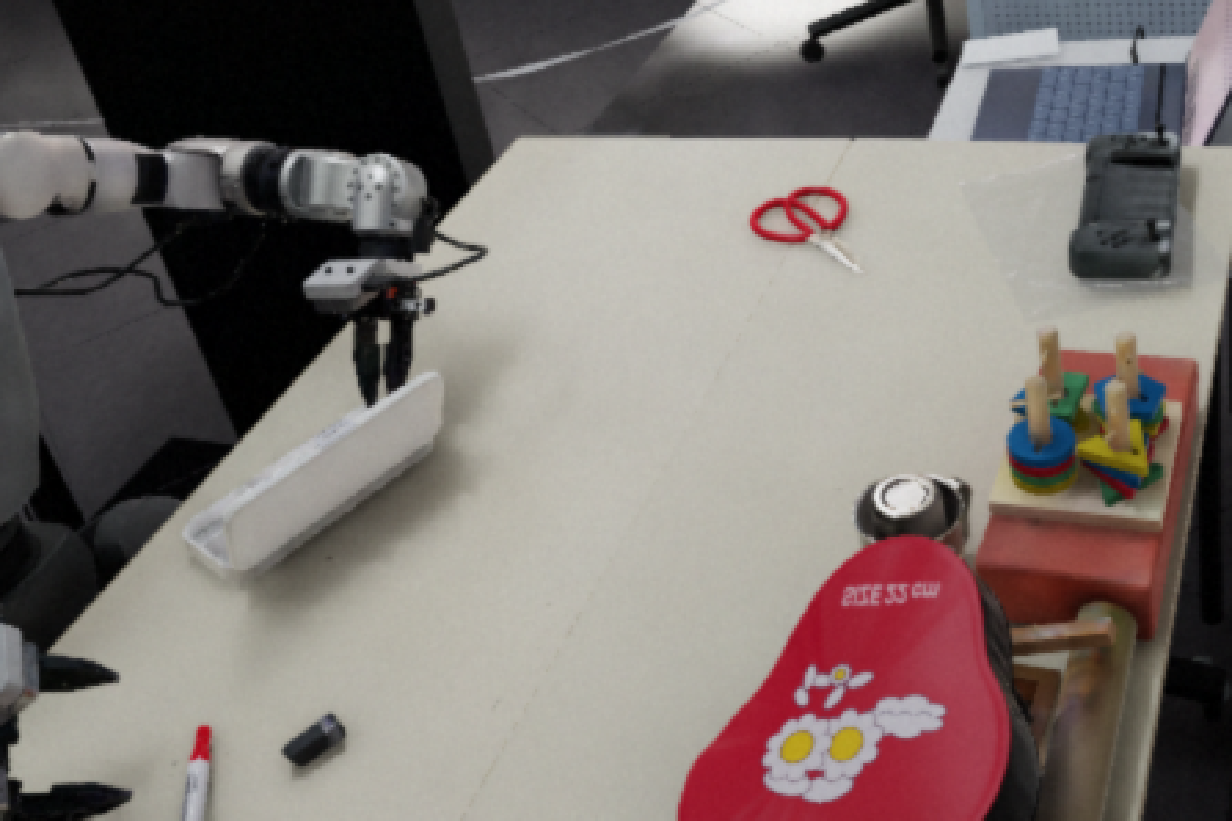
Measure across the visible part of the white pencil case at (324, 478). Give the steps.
Actual size ≈ 21.9 cm
Endpoints: (203, 562), (440, 400)
Size in the image = √((440 - 203)² + (562 - 400)²) = 287 px
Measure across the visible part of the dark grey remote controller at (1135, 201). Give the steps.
Actual size ≈ 8.1 cm
Endpoints: (1083, 198), (1176, 205)
Size in the image = √((1176 - 1083)² + (205 - 198)²) = 93 px
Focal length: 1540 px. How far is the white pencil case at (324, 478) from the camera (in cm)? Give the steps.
Distance = focal length × actual size / size in the image = 1540 × 21.9 / 287 = 117.5 cm
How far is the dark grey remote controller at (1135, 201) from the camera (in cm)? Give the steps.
Distance = focal length × actual size / size in the image = 1540 × 8.1 / 93 = 134.1 cm
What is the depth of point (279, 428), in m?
1.367
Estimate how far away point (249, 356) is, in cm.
255.0
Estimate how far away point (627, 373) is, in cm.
134.9
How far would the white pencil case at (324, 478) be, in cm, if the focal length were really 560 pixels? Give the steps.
Distance = focal length × actual size / size in the image = 560 × 21.9 / 287 = 42.7 cm
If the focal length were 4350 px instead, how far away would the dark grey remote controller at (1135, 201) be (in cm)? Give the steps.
Distance = focal length × actual size / size in the image = 4350 × 8.1 / 93 = 378.9 cm
